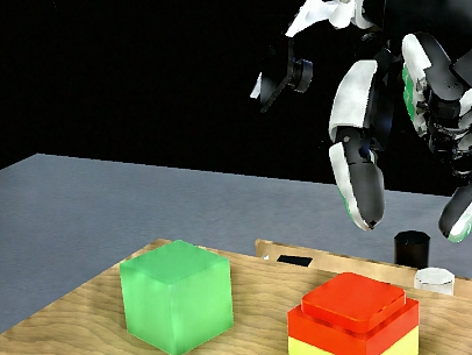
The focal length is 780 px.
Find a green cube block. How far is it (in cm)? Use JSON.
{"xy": [199, 302], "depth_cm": 28.7}
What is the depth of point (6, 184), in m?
0.667
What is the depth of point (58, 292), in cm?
48.4
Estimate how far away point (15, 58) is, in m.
1.028
